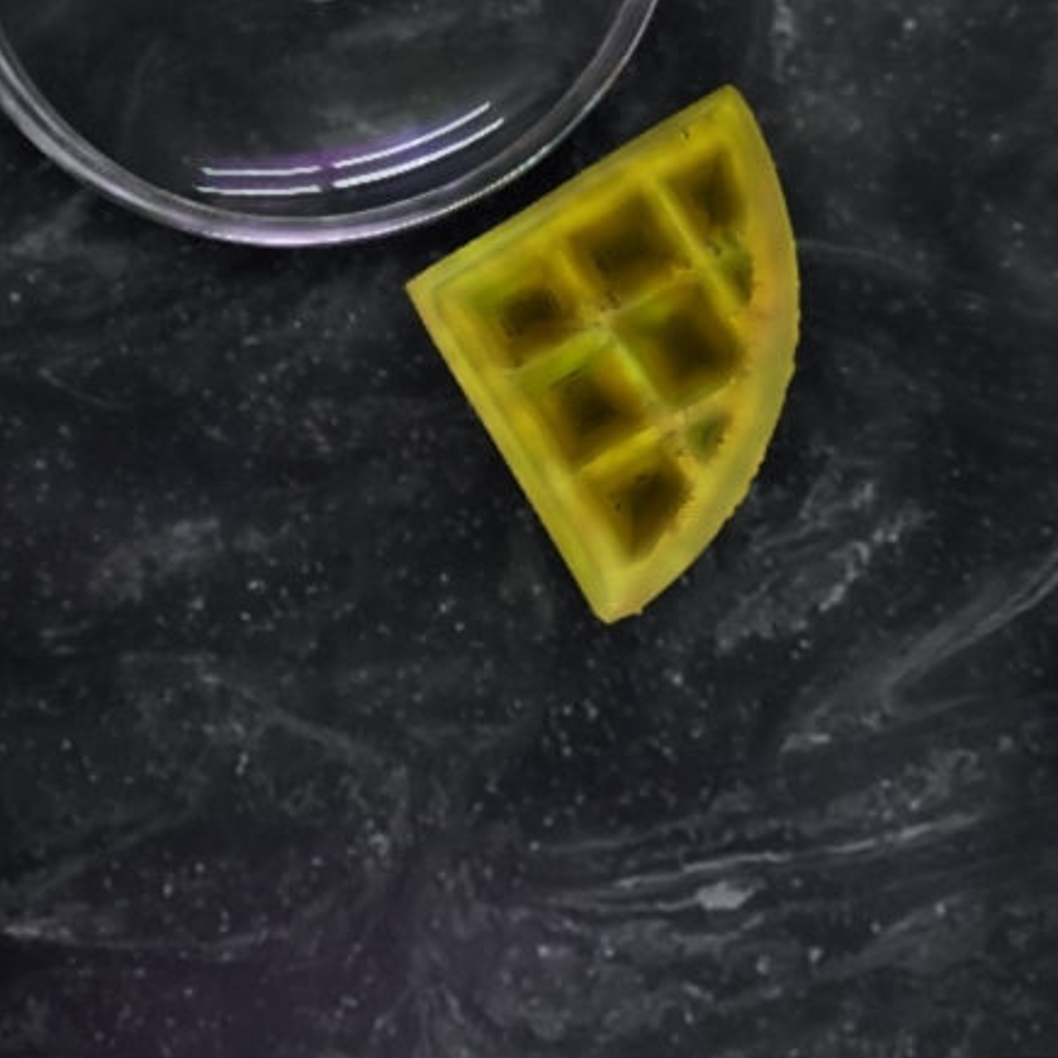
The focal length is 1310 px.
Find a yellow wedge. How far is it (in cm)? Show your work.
Pixel: (618, 307)
Endpoints: (566, 182), (749, 490)
Size in the image = sqrt((749 - 566)^2 + (490 - 182)^2) = 358 px
Actual size ≈ 7.3 cm
Depth = focal length * actual size / size in the image = 1310 * 7.3 / 358 = 26.7 cm
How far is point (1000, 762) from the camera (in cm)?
28.8
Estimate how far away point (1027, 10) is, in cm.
29.7
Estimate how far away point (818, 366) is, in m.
0.293
